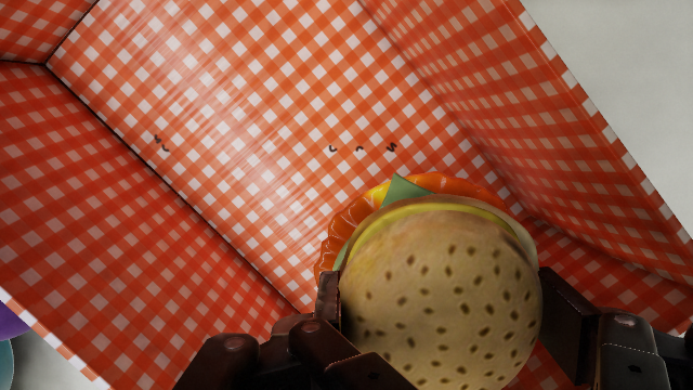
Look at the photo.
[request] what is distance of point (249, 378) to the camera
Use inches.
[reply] 4.2 in
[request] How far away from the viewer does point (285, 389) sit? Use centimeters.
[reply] 10.3 cm
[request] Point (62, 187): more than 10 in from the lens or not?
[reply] nope
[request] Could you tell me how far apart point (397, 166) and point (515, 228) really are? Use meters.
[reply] 0.087 m
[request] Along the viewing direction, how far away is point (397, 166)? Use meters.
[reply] 0.230 m
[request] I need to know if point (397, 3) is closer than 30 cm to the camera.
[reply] yep
